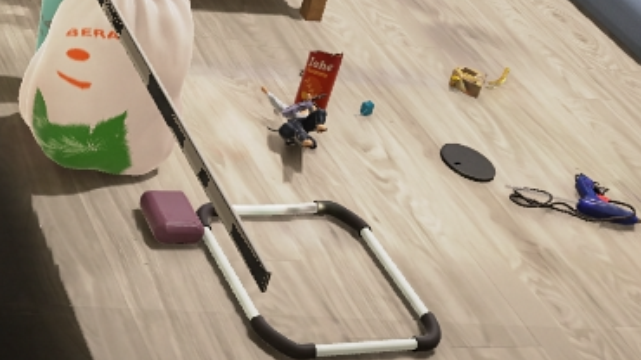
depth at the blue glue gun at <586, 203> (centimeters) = 273
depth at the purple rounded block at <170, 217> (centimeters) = 232
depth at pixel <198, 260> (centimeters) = 231
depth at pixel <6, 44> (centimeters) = 274
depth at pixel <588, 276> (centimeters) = 257
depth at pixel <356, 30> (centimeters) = 318
